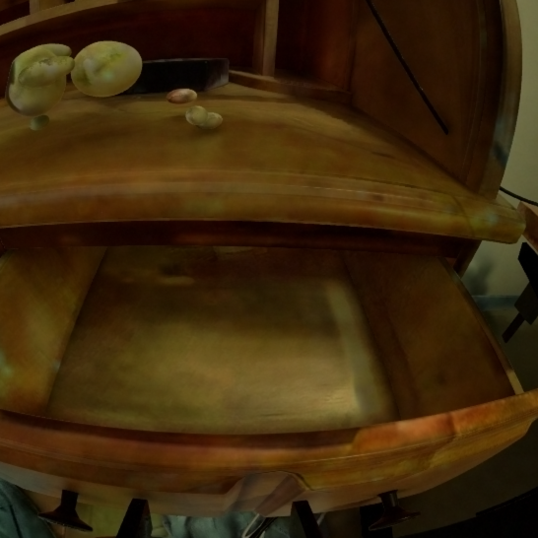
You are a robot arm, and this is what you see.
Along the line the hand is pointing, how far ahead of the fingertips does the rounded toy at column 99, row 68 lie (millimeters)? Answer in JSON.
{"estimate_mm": 26}
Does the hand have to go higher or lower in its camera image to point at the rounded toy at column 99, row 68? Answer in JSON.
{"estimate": "up"}
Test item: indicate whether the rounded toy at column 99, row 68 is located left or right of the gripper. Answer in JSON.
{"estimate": "left"}
